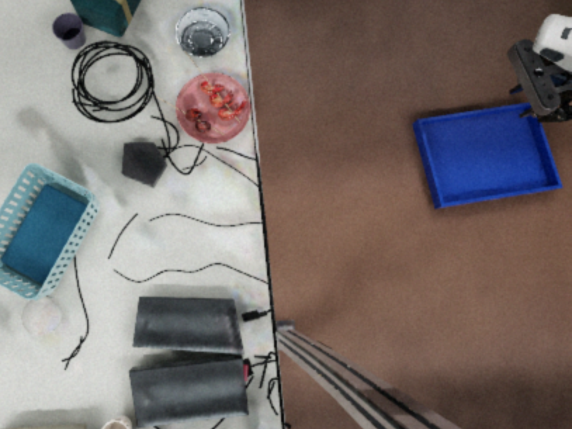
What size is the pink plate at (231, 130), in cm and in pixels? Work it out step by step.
Real size ≈ 19.3 cm
Edge pixels: (175, 108), (250, 108)
Apparent size = 250 - 175 = 75 px
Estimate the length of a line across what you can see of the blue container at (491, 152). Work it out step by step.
Real size ≈ 31.3 cm
Edge pixels: (423, 164), (548, 144)
Apparent size = √((548 - 423)² + (164 - 144)²) = 127 px
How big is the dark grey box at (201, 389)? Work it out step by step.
Real size ≈ 25.0 cm
Edge pixels: (132, 397), (245, 385)
Apparent size = √((245 - 132)² + (397 - 385)²) = 114 px
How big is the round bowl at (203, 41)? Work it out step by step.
Real size ≈ 14.9 cm
Edge pixels: (182, 51), (220, 14)
Apparent size = √((220 - 182)² + (51 - 14)²) = 53 px
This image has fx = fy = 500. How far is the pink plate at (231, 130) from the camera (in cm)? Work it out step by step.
Distance = focal length · real size / apparent size = 500 · 19.3 / 75 = 128.7 cm
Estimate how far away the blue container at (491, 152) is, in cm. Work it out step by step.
Distance = focal length · real size / apparent size = 500 · 31.3 / 127 = 123.2 cm
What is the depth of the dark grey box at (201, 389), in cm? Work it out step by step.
Distance = focal length · real size / apparent size = 500 · 25.0 / 114 = 109.6 cm
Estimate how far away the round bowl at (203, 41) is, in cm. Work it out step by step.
Distance = focal length · real size / apparent size = 500 · 14.9 / 53 = 140.6 cm
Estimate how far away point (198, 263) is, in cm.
122.5
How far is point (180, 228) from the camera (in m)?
1.247
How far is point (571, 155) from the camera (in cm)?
127.9
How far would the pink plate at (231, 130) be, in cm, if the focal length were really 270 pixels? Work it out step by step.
Distance = focal length · real size / apparent size = 270 · 19.3 / 75 = 69.5 cm
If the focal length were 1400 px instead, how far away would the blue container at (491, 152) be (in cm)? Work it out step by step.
Distance = focal length · real size / apparent size = 1400 · 31.3 / 127 = 345.0 cm
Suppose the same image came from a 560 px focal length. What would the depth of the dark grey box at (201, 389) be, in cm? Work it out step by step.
Distance = focal length · real size / apparent size = 560 · 25.0 / 114 = 122.8 cm
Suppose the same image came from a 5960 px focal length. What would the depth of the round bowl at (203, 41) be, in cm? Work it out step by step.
Distance = focal length · real size / apparent size = 5960 · 14.9 / 53 = 1675.5 cm
